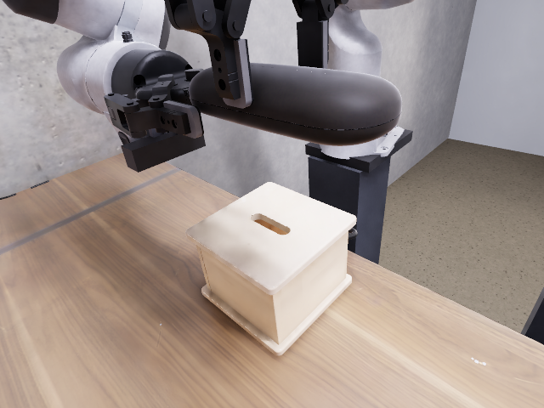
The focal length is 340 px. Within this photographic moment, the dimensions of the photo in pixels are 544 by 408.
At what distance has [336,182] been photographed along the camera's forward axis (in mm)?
781

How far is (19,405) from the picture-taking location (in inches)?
14.27

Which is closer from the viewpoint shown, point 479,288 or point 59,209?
point 59,209

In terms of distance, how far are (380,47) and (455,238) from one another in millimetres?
1464

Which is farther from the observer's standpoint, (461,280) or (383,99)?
(461,280)

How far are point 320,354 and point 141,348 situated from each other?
0.21 meters

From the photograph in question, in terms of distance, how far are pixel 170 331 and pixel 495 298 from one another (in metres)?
1.52

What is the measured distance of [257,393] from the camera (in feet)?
1.15

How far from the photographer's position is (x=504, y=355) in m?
0.36

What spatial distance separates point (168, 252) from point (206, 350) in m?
0.20

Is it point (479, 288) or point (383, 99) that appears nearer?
point (383, 99)

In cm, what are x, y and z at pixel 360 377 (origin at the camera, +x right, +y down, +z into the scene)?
(9.3, 18.2, 35.5)

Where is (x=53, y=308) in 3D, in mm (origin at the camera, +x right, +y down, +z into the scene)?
(-305, 146, 473)

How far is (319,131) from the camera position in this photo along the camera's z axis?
0.594 feet

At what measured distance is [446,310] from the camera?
41.4 centimetres

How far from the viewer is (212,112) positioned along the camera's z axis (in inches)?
9.46

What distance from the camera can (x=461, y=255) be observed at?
169.6 cm
